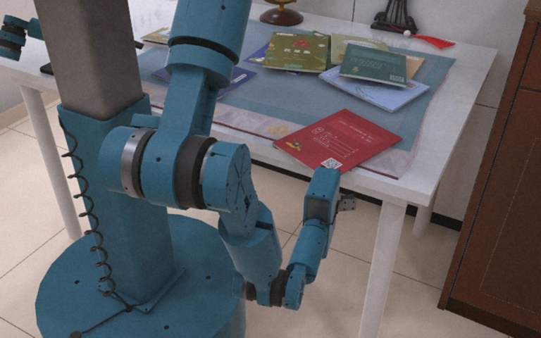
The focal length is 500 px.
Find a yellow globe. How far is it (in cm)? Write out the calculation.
Location: (292, 20)
Edges: (263, 13), (299, 13)
Apparent size = 299 - 263 = 36 px
True size ≈ 12.2 cm
Depth = focal length · true size / apparent size = 500 · 12.2 / 36 = 169.4 cm
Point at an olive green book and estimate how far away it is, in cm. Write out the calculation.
Location: (288, 50)
Edges: (267, 49), (326, 54)
Apparent size = √((326 - 267)² + (54 - 49)²) = 59 px
True size ≈ 16.9 cm
Depth = focal length · true size / apparent size = 500 · 16.9 / 59 = 143.2 cm
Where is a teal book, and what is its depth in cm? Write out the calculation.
Location: (377, 70)
Edges: (343, 59), (406, 70)
Apparent size = √((406 - 343)² + (70 - 59)²) = 64 px
True size ≈ 16.9 cm
Depth = focal length · true size / apparent size = 500 · 16.9 / 64 = 132.0 cm
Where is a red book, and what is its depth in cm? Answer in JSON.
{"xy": [349, 140], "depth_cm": 107.3}
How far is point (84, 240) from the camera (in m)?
1.499
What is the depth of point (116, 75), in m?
0.970
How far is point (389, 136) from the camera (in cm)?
108.6
